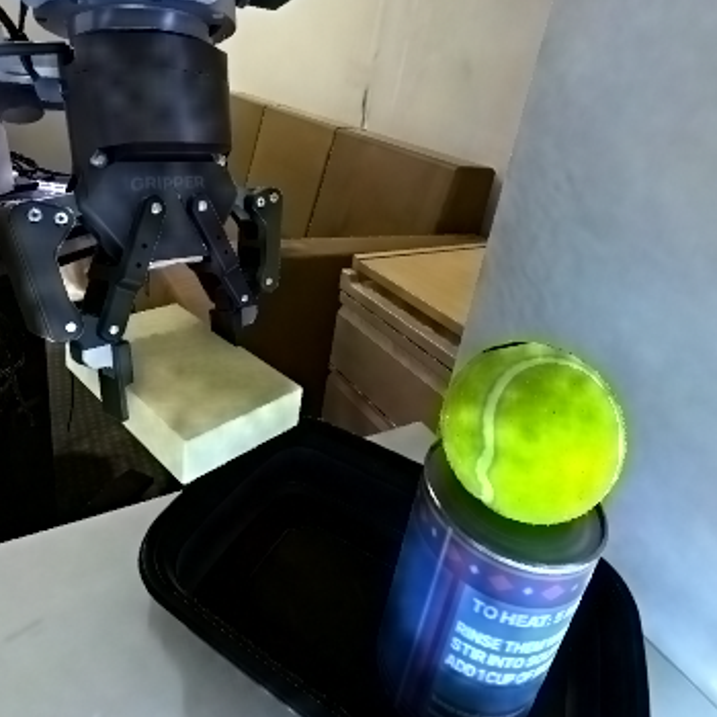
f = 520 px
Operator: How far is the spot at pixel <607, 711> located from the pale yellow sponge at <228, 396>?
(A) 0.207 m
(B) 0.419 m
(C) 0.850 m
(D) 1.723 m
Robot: A
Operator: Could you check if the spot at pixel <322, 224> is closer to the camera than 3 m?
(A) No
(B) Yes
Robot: B
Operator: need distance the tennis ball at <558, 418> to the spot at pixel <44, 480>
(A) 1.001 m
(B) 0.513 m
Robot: A
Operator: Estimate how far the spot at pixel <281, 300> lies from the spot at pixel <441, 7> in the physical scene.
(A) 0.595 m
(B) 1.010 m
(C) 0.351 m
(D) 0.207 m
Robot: B
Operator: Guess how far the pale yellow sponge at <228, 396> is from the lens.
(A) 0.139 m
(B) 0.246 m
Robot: B
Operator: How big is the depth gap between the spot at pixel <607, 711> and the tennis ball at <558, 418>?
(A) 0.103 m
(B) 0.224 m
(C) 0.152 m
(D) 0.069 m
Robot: D
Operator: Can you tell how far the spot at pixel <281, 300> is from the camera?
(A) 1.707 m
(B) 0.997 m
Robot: B
